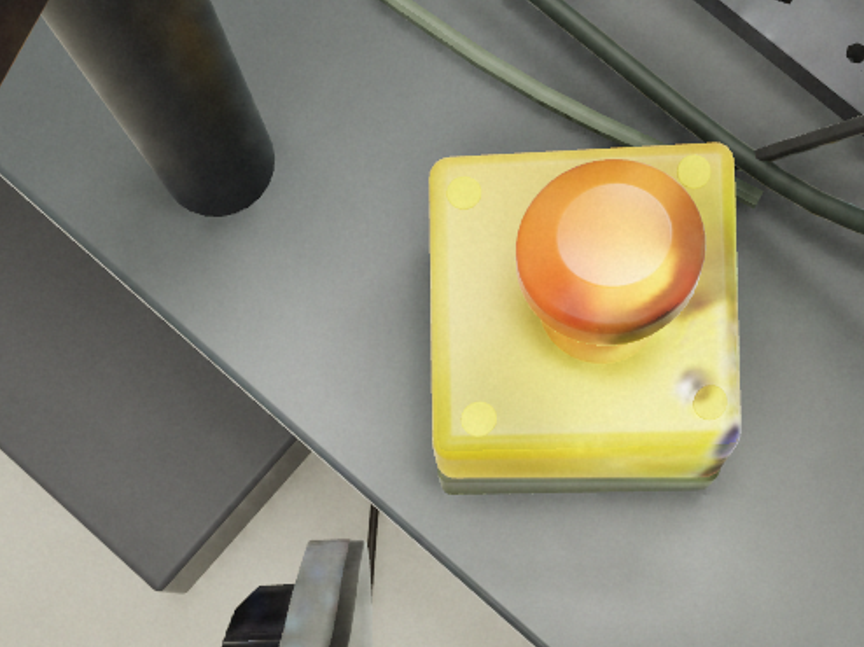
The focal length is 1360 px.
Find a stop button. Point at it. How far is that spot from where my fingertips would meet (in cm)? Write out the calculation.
Where the fingertips would meet: at (722, 562), depth ≈ 16.8 cm
Stop button: at (544, 327), depth ≈ 30.9 cm
Ahead = object depth - fingertip depth = 30.9 - 16.8 = 14.1 cm
Right of the fingertips ≈ -1.0 cm
Down from the fingertips ≈ -3.4 cm
Straight-line distance = √(ahead² + right² + down²) = √(14.1² + (-1.0)² + (-3.4)²) = 14.5 cm
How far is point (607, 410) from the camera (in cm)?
30.9
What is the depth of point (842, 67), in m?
0.37
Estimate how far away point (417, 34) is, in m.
0.38
